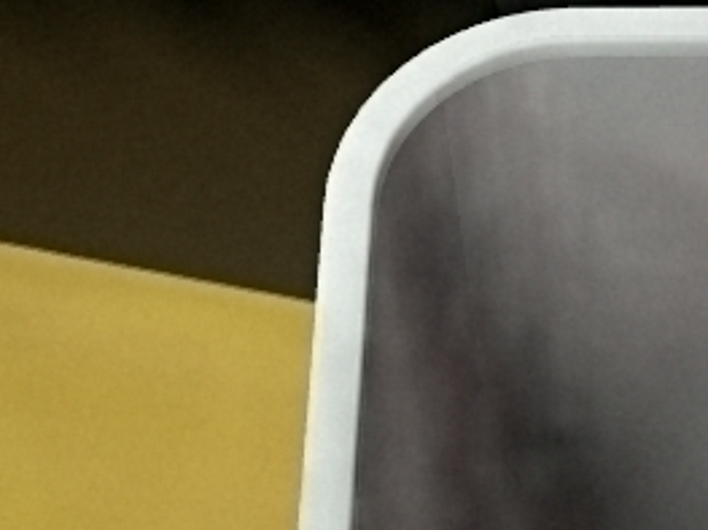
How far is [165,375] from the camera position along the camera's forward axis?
0.435 meters

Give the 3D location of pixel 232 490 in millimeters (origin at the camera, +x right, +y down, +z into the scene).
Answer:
(-20, 38, 421)

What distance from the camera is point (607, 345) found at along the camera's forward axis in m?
0.316

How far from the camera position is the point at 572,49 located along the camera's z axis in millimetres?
267

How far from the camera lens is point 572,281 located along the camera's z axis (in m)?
0.304

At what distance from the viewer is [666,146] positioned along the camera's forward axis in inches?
11.05

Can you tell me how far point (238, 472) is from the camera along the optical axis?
42.3cm

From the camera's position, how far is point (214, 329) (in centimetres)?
43.9

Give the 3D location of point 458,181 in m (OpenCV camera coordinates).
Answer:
(0.012, -0.009, 0.279)

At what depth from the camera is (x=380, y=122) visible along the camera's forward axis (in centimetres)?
26.1

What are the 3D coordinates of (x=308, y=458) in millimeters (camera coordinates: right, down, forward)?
(-4, 19, 240)

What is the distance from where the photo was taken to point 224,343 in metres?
0.437
